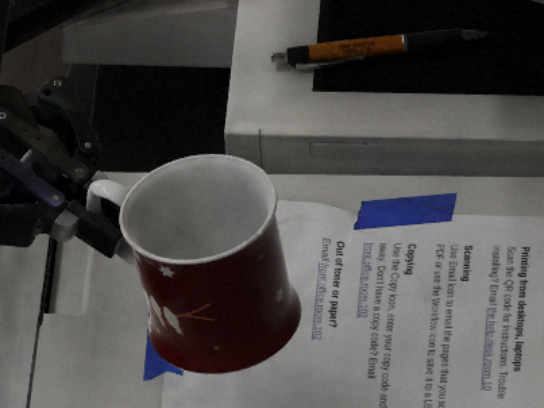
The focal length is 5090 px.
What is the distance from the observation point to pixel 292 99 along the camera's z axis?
3.243m

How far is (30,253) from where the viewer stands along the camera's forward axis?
3.188m

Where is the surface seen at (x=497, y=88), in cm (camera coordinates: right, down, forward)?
(14.3, -7.3, 323.8)

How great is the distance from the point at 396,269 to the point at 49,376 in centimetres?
22.7

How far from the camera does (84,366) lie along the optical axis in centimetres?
311.7

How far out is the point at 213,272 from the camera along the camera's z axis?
2.937 metres

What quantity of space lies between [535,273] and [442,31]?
0.643 feet

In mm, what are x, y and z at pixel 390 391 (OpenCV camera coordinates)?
(72, 113, 3091)

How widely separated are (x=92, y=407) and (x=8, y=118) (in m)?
0.191

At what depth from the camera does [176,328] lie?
2978 mm

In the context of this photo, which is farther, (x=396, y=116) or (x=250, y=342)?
(x=396, y=116)

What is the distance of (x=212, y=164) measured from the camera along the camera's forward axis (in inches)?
117.83

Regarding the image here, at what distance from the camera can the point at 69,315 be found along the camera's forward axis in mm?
3147

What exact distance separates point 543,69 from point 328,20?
0.477ft

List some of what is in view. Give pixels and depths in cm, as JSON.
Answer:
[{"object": "orange pen", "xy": [420, 42], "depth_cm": 325.8}]

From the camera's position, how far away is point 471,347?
10.209 ft
